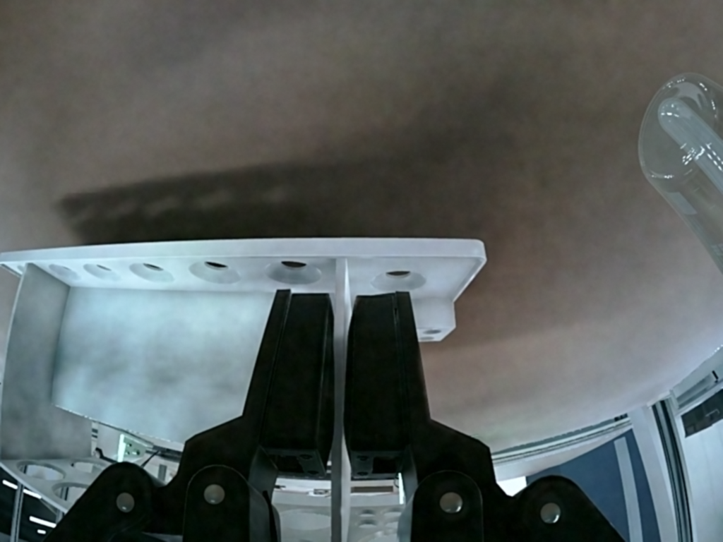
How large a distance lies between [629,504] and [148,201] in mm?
1641

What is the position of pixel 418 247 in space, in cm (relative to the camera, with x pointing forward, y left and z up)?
(8.9, -1.6, 0.7)

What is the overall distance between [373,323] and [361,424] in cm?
2.9

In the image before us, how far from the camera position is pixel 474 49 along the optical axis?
90mm

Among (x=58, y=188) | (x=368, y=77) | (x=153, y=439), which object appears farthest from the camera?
(x=153, y=439)

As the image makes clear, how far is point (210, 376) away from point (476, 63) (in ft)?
0.492

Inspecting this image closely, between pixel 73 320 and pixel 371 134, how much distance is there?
0.164 m

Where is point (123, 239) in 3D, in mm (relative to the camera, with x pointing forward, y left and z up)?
(157, 143, 19)

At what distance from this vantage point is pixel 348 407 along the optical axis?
0.211 feet

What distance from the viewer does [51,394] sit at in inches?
3.77

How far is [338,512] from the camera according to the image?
6.3 cm

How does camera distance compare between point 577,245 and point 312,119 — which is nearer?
point 312,119

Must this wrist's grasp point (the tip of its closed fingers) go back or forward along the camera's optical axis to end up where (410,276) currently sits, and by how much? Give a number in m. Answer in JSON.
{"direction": "forward", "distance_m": 0.018}

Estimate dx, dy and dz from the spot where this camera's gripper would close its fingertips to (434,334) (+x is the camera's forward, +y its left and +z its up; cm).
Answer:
(3.7, -3.6, -1.2)

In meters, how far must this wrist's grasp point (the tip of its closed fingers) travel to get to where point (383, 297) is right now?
0.015

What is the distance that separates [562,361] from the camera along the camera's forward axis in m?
0.283

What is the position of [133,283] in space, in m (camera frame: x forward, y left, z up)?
(0.113, 0.096, -0.005)

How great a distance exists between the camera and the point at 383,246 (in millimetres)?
89

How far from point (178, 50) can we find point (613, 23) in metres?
0.167

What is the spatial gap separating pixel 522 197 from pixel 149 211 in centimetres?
18.9

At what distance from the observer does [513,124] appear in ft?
0.365

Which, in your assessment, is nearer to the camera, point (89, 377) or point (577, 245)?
point (89, 377)

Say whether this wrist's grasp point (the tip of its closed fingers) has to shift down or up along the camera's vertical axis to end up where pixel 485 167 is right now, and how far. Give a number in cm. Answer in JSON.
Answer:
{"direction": "up", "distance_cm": 6.0}

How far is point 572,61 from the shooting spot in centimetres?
8.7

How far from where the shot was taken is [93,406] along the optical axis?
0.318 ft

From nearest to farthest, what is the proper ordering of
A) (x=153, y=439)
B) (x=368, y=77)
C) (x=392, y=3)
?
(x=392, y=3)
(x=368, y=77)
(x=153, y=439)
